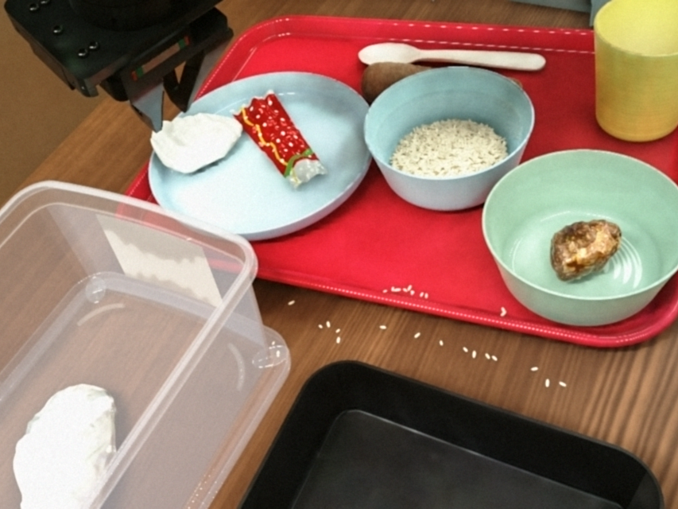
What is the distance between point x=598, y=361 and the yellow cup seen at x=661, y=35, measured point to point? about 249 mm
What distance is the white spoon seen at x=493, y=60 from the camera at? about 605 mm
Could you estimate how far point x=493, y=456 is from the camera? about 400 mm
